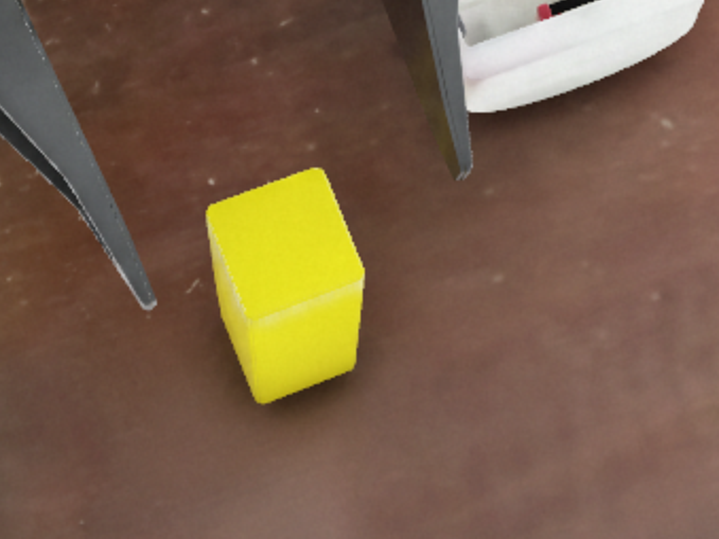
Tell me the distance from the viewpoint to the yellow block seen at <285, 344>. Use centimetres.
41.8 cm
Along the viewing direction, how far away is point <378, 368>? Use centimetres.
47.1 cm
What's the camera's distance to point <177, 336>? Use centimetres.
47.2 cm
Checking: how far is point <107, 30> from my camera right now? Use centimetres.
49.5 cm
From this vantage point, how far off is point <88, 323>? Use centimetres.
47.2 cm
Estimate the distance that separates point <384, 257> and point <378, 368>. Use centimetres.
3.0 cm
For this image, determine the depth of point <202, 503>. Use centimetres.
46.0 cm
